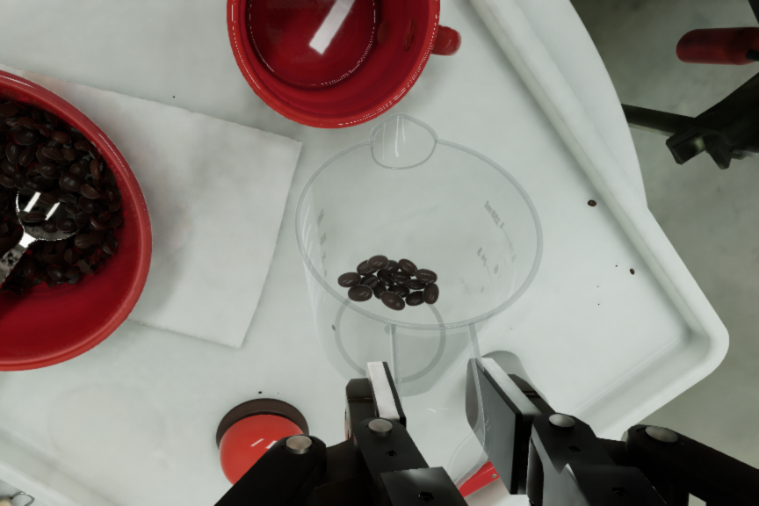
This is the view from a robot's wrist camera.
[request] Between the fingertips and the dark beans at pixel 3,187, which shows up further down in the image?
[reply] the fingertips
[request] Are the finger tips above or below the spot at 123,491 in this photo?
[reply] above
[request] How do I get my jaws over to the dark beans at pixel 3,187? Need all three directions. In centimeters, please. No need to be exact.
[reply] 21 left, 5 up and 15 forward
